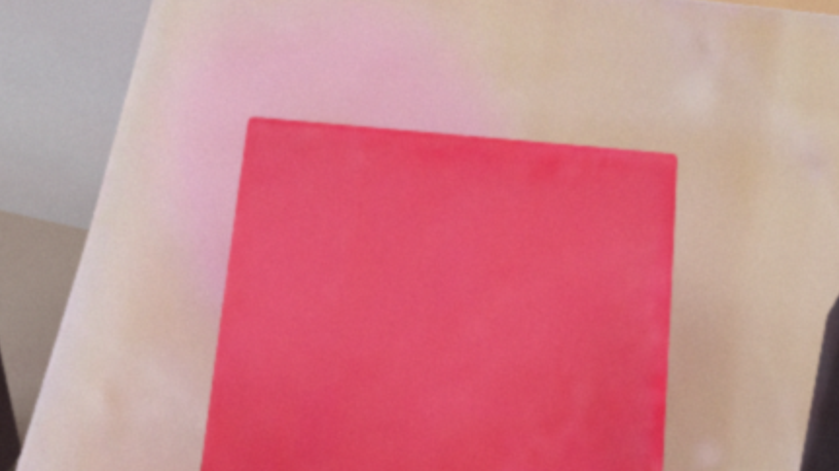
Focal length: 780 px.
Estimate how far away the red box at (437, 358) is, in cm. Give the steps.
Actual size ≈ 6.5 cm
Edge pixels: (218, 338), (667, 379)
Size in the image = √((667 − 218)² + (379 − 338)²) = 451 px
Depth = focal length × actual size / size in the image = 780 × 6.5 / 451 = 11.2 cm
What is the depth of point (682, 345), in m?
0.21
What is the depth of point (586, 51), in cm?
21.8
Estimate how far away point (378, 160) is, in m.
0.12
